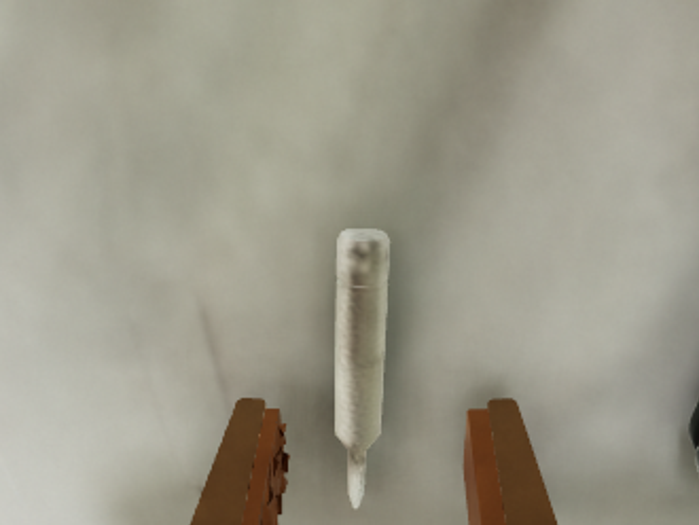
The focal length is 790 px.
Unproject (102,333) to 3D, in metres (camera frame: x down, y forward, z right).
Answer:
(0.012, 0.129, -0.041)

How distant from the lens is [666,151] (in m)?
0.108

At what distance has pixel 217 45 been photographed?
10.4cm

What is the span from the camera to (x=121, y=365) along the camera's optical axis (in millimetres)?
133

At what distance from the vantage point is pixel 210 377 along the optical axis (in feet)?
0.435

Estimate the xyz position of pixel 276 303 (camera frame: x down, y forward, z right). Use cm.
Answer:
(0.6, 12.3, -1.1)

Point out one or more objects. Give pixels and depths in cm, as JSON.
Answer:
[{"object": "small screwdriver", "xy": [361, 392], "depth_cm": 12.6}]

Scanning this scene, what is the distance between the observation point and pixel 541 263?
11.9 centimetres

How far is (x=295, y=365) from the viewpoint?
0.129m

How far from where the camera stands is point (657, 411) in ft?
0.440

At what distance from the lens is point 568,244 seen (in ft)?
0.383
